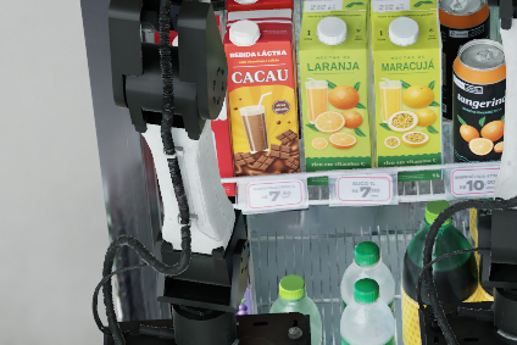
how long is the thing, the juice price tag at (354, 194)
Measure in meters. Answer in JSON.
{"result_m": 0.07}
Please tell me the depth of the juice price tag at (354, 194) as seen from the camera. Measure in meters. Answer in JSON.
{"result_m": 2.95}
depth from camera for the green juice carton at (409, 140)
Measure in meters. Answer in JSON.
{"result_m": 2.93}
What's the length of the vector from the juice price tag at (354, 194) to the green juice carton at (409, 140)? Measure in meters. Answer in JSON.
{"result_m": 0.09}
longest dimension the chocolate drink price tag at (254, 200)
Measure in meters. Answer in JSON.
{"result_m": 0.08}
